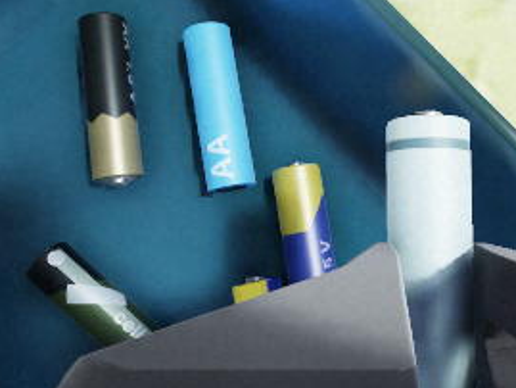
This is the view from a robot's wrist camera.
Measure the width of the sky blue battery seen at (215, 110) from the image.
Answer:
around 13 millimetres
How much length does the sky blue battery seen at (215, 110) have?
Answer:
around 50 millimetres
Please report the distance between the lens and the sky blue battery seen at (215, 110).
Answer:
around 184 millimetres
